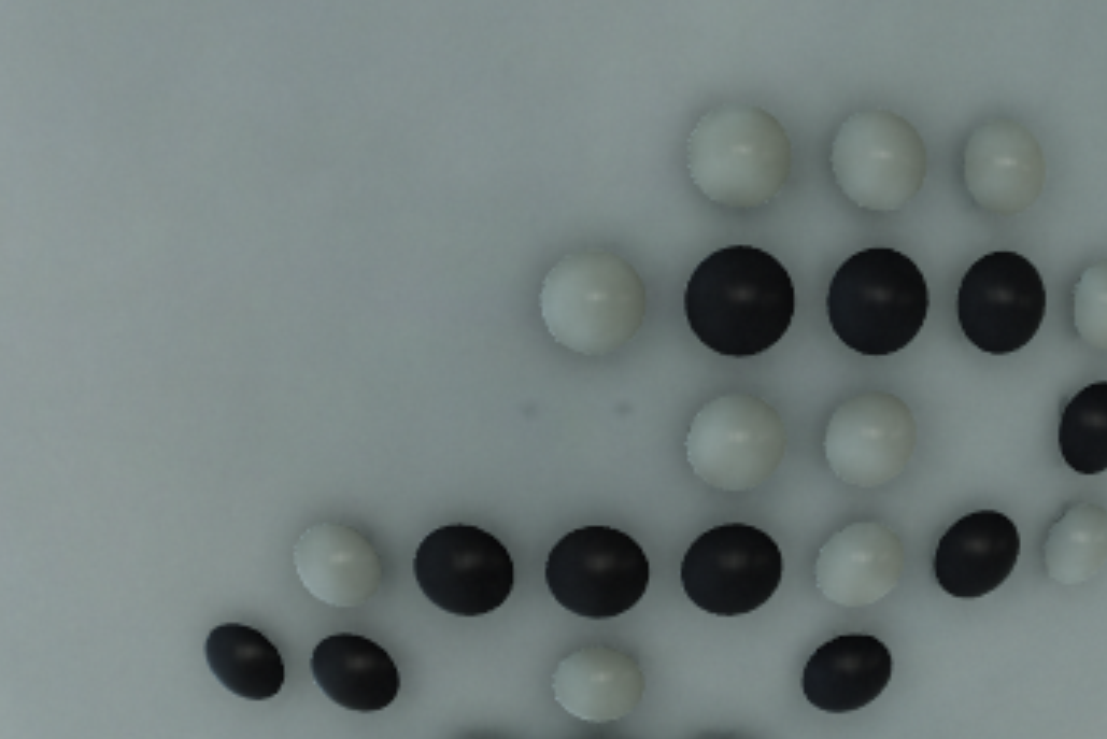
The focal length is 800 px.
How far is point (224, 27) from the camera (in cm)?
12.4
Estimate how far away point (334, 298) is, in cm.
13.1
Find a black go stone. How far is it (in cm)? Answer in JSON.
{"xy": [727, 295], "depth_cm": 12.5}
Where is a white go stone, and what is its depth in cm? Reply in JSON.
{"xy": [330, 563], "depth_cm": 13.2}
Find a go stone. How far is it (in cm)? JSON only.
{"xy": [576, 682], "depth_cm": 13.7}
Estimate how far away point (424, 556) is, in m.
0.134
